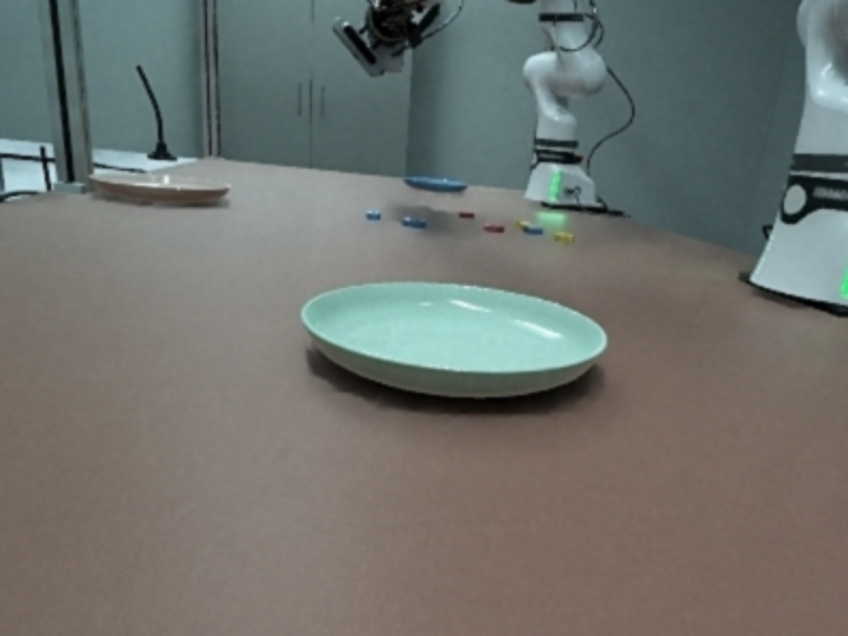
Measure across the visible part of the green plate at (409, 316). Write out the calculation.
Physical span ≈ 18.3 cm
Edge pixels: (310, 333), (606, 347)
Apparent span = √((606 - 310)² + (347 - 333)²) = 296 px
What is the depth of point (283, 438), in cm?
27.8
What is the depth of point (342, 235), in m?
0.844
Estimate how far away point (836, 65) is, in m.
0.701
